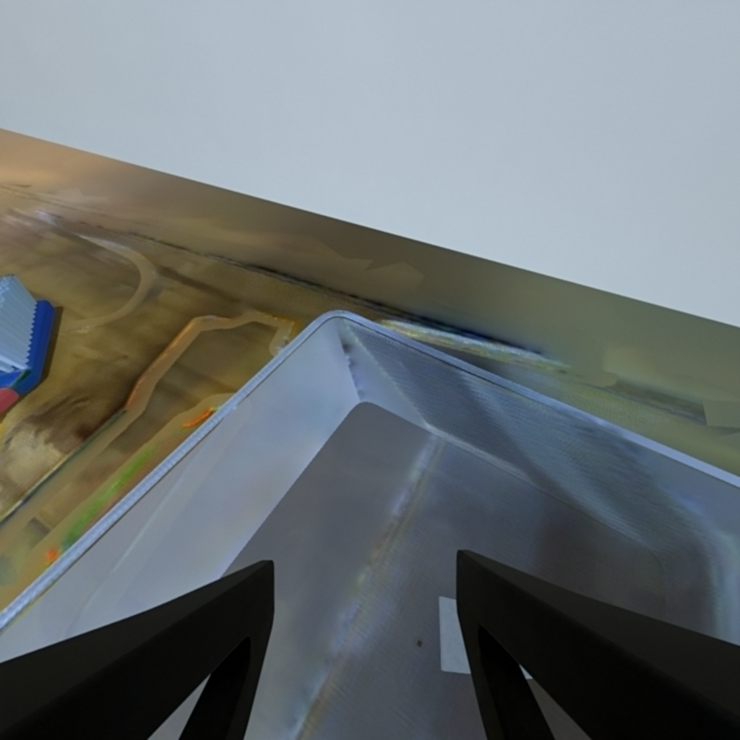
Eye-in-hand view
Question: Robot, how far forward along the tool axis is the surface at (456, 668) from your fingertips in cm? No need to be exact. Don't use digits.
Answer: three centimetres

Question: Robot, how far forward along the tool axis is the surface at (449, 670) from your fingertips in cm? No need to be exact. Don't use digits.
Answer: three centimetres

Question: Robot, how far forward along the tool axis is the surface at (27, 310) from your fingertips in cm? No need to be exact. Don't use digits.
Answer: thirteen centimetres

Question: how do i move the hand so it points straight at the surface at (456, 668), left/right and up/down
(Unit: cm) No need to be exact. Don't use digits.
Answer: three centimetres to the right, five centimetres down

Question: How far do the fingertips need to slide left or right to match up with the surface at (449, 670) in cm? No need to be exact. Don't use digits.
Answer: three centimetres to the right

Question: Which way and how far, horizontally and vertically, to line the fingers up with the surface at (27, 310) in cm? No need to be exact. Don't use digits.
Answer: twenty-one centimetres to the left, eight centimetres up

